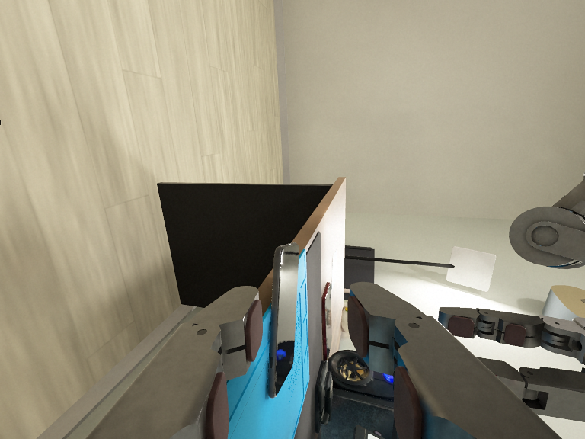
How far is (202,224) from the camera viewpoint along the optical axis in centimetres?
110.1

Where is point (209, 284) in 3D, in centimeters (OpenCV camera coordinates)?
(-36.5, 28.5, 119.3)

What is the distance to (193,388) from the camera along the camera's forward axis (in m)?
0.10

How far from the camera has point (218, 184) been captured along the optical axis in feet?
3.36

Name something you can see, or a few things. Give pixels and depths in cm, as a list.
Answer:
- black phone stand (324, 376): 52.0 cm
- smartphone (326, 331): 56.4 cm

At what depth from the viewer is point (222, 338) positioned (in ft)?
0.47

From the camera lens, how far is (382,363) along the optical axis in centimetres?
14.7

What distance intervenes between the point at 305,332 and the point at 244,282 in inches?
30.74

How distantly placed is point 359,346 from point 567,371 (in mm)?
287

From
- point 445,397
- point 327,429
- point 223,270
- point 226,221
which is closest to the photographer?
point 445,397

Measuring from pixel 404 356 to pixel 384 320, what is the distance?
3.3 cm

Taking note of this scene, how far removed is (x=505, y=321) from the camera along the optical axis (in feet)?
1.21

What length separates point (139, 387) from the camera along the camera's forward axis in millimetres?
98

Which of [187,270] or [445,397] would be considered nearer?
[445,397]

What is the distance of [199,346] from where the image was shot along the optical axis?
121 mm

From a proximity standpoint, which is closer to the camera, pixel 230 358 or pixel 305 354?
pixel 230 358

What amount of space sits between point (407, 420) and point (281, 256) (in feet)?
0.52

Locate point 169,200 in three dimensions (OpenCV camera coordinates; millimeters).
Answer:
(-501, -79, 1109)
